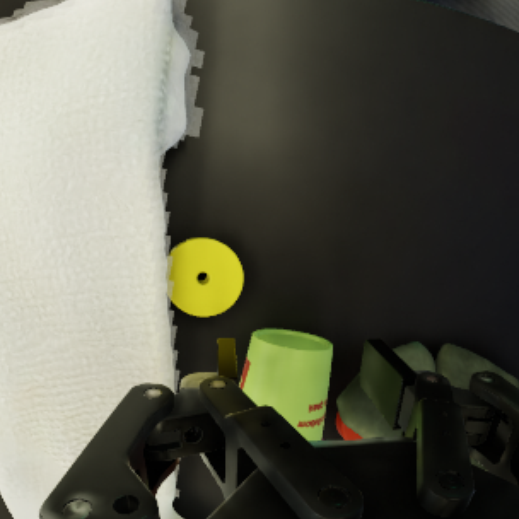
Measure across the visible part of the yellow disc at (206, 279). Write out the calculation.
True span ≈ 3.5 cm
Edges: (206, 237), (206, 315)
Span in the image = 315 - 237 = 78 px
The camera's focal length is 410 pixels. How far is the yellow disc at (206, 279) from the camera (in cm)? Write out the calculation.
Distance = focal length · true span / span in the image = 410 · 3.5 / 78 = 18.4 cm
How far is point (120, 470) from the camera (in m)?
0.08
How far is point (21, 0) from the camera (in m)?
0.15
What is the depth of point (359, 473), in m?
0.08
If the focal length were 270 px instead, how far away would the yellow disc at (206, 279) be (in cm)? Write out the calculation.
Distance = focal length · true span / span in the image = 270 · 3.5 / 78 = 12.1 cm
